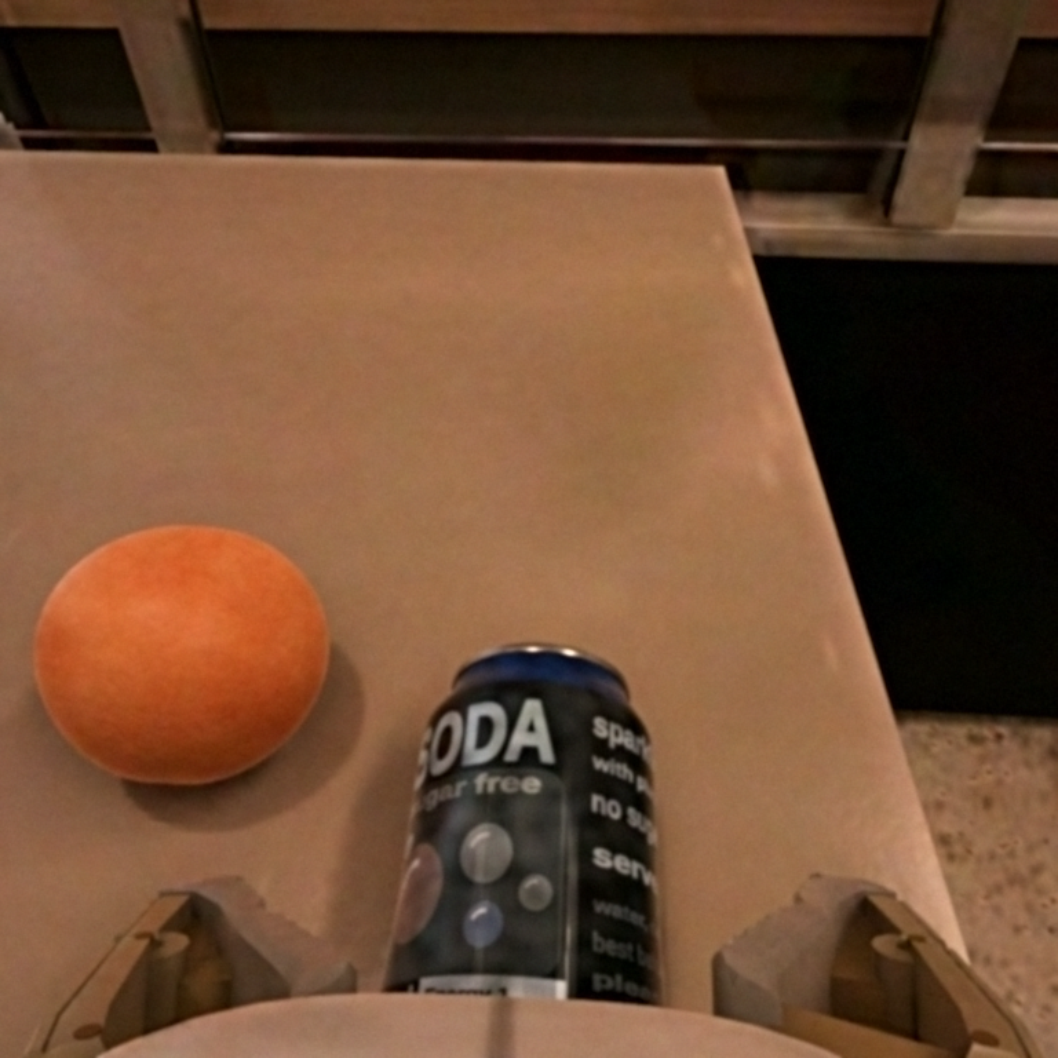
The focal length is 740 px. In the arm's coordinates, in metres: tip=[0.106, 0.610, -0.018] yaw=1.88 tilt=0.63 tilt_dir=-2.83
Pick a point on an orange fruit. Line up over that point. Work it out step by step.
Orange fruit: at (221, 623)
Going straight down, the gripper lands at: (531, 988)
Offset right in the image ≈ -0.083 m
Offset up in the image ≈ 0.071 m
Image right, in the arm's axes = (cos(yaw), sin(yaw)) = (cos(1.88), sin(1.88)) = (-0.304, 0.953)
Image up, in the arm's axes = (-sin(yaw), cos(yaw)) = (-0.953, -0.304)
Move = offset right · image right + offset up · image up = -0.083 · (-0.304, 0.953) + 0.071 · (-0.953, -0.304) = (-0.042, -0.101) m
New position = tip + move = (0.106, 0.610) + (-0.042, -0.101) = (0.064, 0.509) m
Length of the move = √((-0.042)² + (-0.101)²) = 0.109 m
Lined up before moving (within 0.02 m)? 0.109 ≥ 0.02, so no
